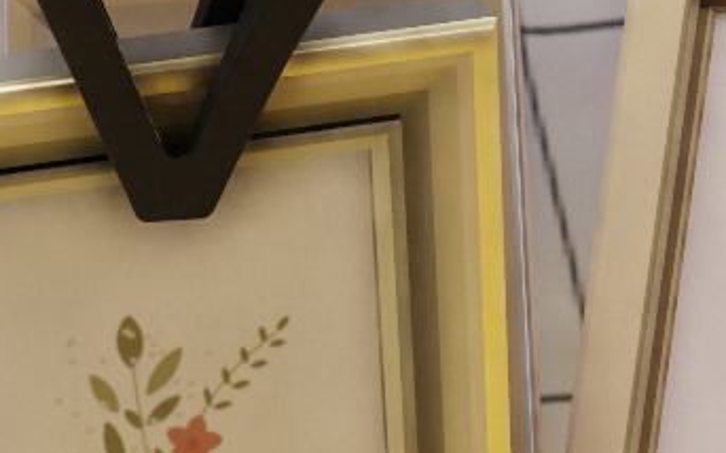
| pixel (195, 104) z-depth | 47.1 cm |
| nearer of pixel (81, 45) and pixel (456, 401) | Pixel (81, 45) |
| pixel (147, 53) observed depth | 47.1 cm |
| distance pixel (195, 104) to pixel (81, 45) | 3.4 cm |
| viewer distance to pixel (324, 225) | 49.4 cm |
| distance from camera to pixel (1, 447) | 49.8 cm |
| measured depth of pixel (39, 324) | 48.9 cm |
